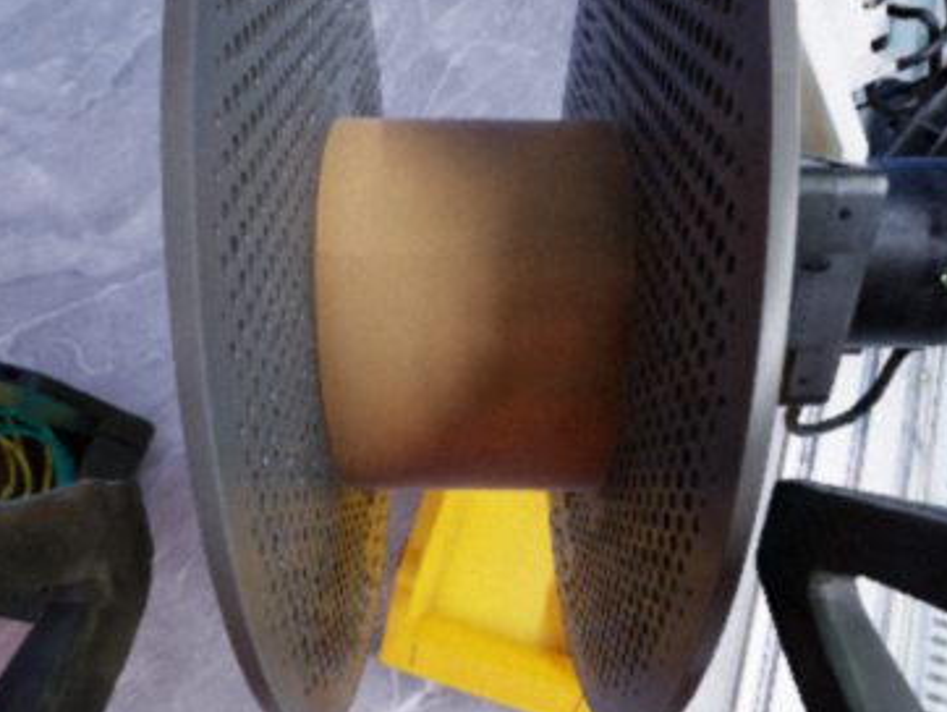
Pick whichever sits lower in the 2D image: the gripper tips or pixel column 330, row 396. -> The gripper tips
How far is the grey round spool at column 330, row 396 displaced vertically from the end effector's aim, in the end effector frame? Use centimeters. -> Up: 0.6 cm
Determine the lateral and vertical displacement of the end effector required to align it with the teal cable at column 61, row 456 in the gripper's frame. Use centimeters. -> Left: 22.5 cm; down: 10.7 cm
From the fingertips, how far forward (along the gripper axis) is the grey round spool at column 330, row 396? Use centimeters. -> 3.9 cm
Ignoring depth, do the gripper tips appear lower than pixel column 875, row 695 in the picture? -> No
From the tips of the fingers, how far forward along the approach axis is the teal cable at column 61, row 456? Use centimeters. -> 24.7 cm
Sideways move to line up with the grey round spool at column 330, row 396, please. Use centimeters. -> Left: 2.6 cm
